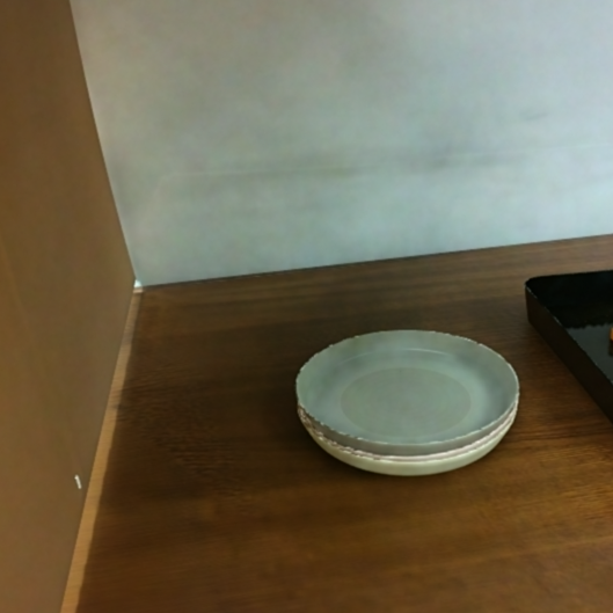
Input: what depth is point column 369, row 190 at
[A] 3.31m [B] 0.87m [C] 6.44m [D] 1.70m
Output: [B]
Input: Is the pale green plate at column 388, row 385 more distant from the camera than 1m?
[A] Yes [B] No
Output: [B]
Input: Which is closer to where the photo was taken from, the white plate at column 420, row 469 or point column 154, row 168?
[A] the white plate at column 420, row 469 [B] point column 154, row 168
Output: [A]
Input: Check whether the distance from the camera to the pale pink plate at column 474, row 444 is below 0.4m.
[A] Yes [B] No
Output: [B]
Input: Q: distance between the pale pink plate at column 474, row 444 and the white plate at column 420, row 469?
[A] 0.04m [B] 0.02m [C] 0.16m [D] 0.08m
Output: [A]
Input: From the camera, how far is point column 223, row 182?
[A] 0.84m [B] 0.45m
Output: [A]
